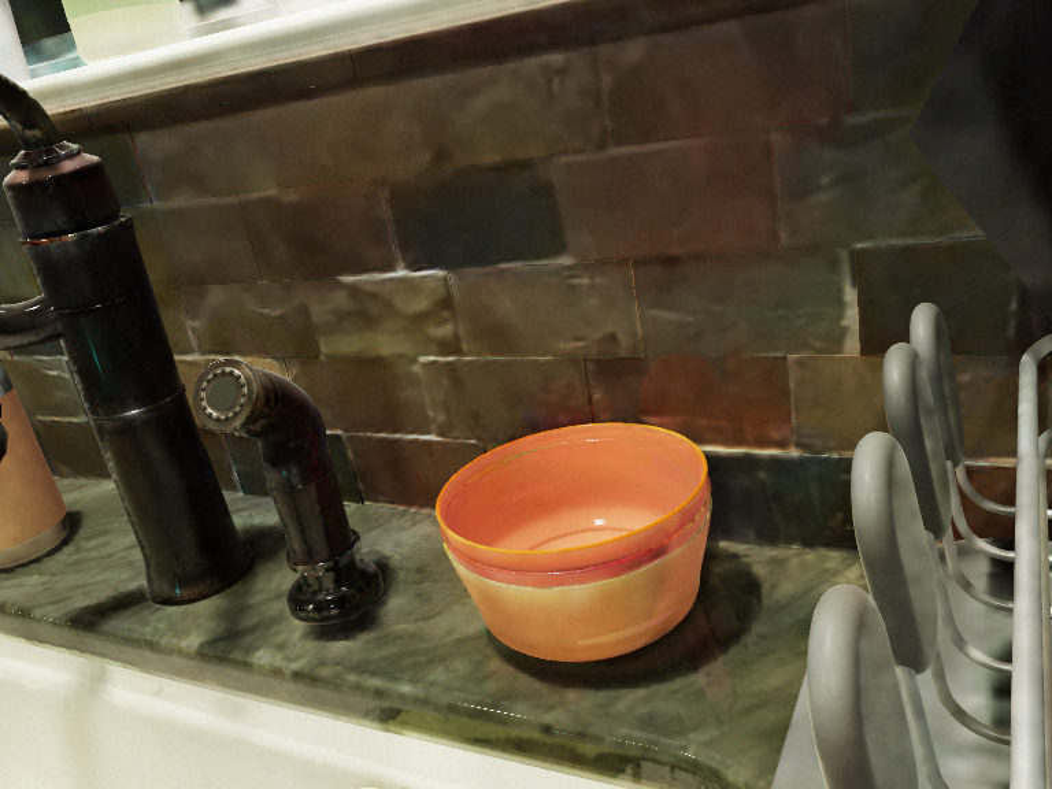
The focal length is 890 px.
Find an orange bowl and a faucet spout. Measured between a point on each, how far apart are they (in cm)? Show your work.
Orange bowl: at (633, 497), depth ≈ 44.0 cm
Faucet spout: at (21, 317), depth ≈ 42.3 cm
Gap in the image plane ≈ 30.5 cm
Depth gap = 44.0 - 42.3 = 1.7 cm
Distance = √(gap in the image plane² + depth gap²) = √(30.5² + 1.7²) = 30.5 cm
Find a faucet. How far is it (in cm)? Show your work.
Pixel: (81, 278)
Edges: (77, 232), (209, 597)
Apparent span = √((209 - 77)² + (597 - 232)²) = 388 px
Physical span ≈ 19.8 cm
Distance = focal length · physical span / apparent span = 890 · 19.8 / 388 = 45.4 cm
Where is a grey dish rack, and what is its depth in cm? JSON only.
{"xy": [858, 730], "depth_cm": 14.6}
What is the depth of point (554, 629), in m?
0.356
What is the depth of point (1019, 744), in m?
0.146
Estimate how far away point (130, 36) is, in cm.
48.9
